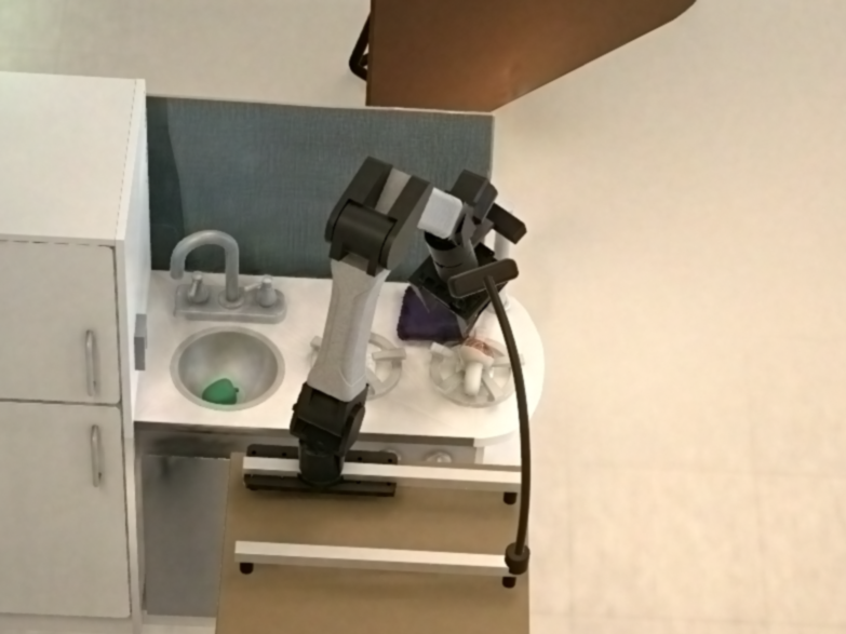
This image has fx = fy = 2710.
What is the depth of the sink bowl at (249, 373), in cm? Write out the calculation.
Real size ≈ 16.3 cm
Edge pixels: (169, 368), (284, 368)
Size in the image = 284 − 169 = 115 px
Distance = focal length × real size / size in the image = 2710 × 16.3 / 115 = 384.1 cm
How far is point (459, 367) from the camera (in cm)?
388.9
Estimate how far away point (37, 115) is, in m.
3.634
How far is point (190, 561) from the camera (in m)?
4.009
